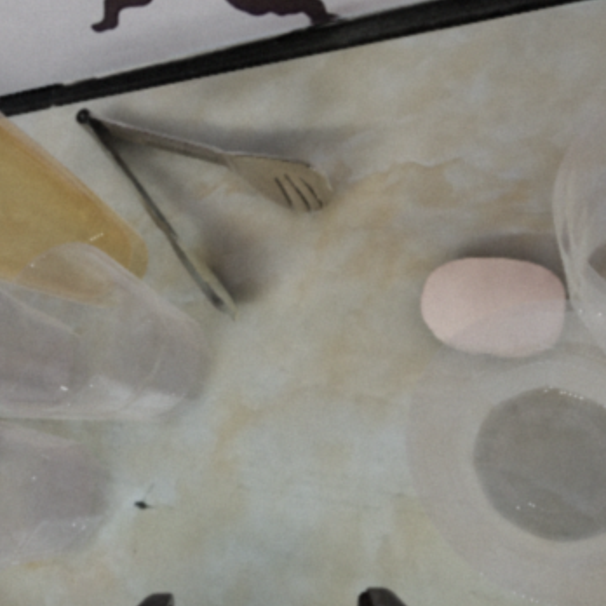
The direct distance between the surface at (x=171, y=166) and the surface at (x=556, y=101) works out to 23.6 cm.
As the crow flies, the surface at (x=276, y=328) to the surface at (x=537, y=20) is 21.6 cm.
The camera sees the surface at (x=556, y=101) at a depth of 28.3 cm.
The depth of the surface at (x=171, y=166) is 37.4 cm.
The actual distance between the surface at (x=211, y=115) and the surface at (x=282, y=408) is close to 21.1 cm.
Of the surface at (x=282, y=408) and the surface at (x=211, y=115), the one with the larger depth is the surface at (x=211, y=115).
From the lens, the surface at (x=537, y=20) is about 30.2 cm away.
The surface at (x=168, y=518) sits 28.9 cm from the camera.
